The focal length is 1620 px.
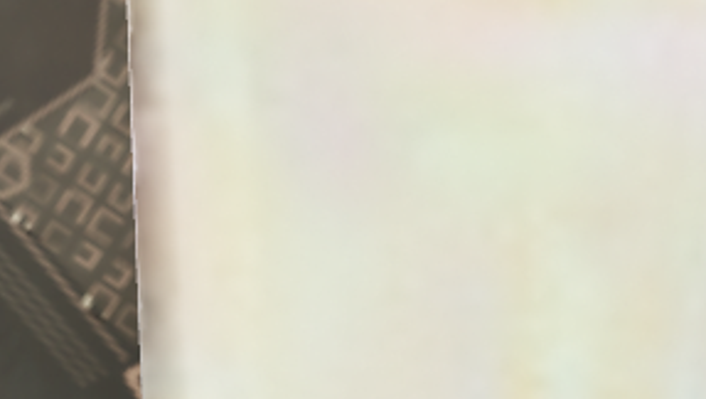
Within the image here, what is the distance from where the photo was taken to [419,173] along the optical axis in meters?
0.152

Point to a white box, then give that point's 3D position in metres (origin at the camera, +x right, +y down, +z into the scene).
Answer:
(537, 222), at (0.017, 0.002, 0.153)

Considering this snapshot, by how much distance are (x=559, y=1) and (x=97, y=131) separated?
0.283 feet

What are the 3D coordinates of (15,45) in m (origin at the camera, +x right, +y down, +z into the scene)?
(-0.044, -0.020, 0.212)

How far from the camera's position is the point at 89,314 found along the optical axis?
22.2 cm

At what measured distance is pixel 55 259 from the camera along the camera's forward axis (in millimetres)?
220

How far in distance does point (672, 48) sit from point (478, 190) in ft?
0.073

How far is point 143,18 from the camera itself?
14.9cm

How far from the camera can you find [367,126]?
151mm

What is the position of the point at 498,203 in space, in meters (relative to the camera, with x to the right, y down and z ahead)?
(0.014, 0.000, 0.152)

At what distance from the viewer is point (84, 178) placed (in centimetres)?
21.7

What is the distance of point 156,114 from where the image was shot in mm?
151

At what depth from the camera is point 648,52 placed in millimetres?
148
